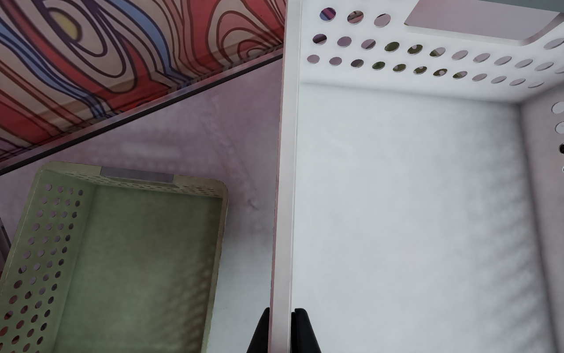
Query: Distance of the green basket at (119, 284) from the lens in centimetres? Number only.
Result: 31.3
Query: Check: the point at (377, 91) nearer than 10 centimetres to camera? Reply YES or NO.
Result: NO
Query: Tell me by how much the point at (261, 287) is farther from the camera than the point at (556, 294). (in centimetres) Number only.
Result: 17.8
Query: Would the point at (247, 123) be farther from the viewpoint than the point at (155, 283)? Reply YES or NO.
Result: YES
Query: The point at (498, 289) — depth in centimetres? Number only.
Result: 15.7
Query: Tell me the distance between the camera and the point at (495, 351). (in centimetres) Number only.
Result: 15.0
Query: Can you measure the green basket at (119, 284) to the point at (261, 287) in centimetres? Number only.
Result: 19.2
